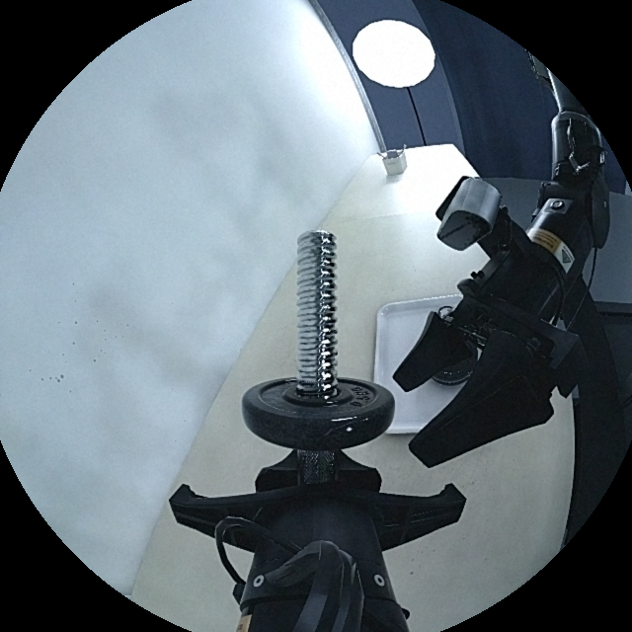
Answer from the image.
Depth of point (301, 429) from the viewer (millimetres)? Use a full sentence.
In camera coordinates, point (301, 429) has a depth of 91 mm.
What's the camera depth reading for the black plate at pixel (344, 424) (millimetres)? Use a full sentence.
From the lens, the black plate at pixel (344, 424) is about 93 mm away.
How much farther away does point (230, 88) sit than the silver dumbbell bar at pixel (317, 348) (millimetres)? Use a full sentence.
Along the optical axis, point (230, 88) is offset behind the silver dumbbell bar at pixel (317, 348) by 317 mm.
